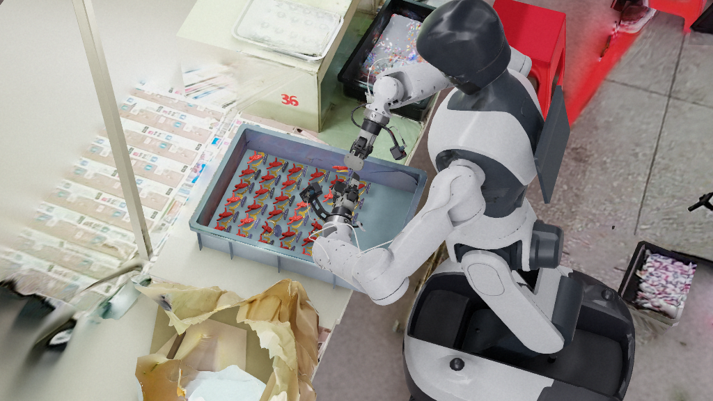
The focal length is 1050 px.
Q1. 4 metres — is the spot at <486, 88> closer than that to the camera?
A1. Yes.

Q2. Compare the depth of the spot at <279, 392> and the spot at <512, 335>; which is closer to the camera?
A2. The spot at <279, 392>.

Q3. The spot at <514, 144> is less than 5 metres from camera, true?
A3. Yes.

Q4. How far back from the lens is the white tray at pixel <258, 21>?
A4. 3.27 metres.

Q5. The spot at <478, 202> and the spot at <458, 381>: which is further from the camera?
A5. The spot at <458, 381>.

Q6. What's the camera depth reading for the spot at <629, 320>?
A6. 3.45 metres.

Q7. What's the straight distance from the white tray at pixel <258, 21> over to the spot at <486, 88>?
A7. 0.98 metres.

